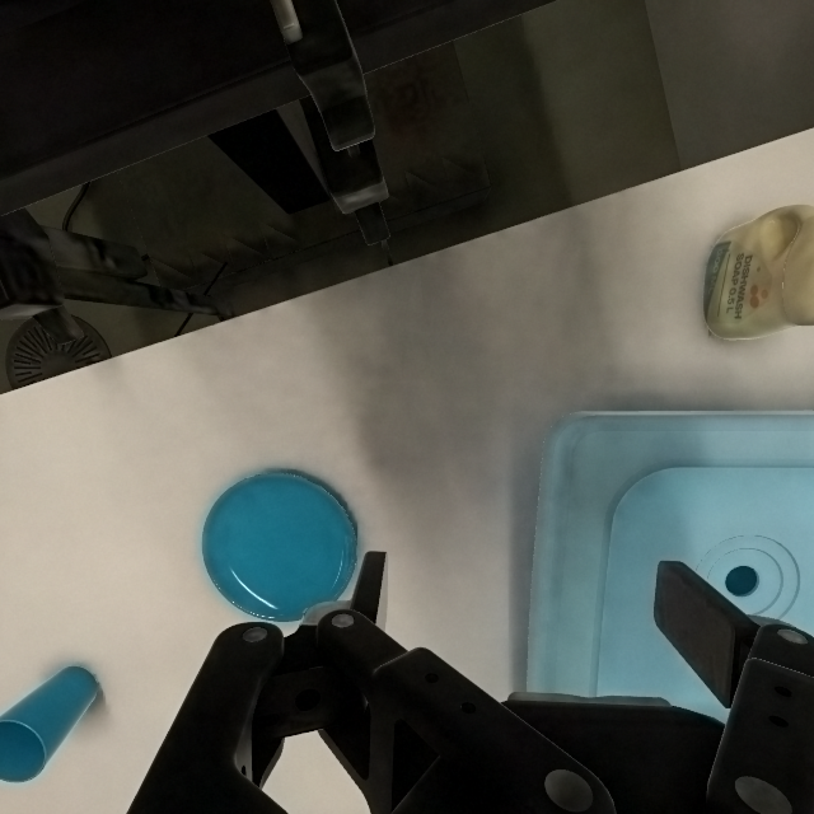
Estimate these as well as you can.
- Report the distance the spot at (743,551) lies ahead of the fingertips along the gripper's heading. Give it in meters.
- Roughly 0.101 meters ahead of the tips.
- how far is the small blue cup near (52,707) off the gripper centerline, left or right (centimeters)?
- From here, 25.5 centimeters left.
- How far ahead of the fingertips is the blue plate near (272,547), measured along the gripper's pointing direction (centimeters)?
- It's 13.4 centimeters.
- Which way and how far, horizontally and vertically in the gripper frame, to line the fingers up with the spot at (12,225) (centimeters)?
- The gripper should go 23.4 centimeters left and 13.3 centimeters up.
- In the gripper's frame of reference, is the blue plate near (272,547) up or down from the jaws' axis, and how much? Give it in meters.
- Go 0.055 meters down.
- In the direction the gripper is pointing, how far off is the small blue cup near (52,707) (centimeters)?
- Roughly 10.2 centimeters.
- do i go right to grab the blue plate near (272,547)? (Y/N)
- N
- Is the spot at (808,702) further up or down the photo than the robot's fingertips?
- The spot at (808,702) is further down in the photo.
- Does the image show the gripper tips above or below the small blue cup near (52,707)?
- The gripper tips appear above the small blue cup near (52,707) in the image.
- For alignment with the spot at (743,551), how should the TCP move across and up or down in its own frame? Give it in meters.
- To center the spot at (743,551) on the tool axis, the gripper moves 0.148 meters right and 0.040 meters down.
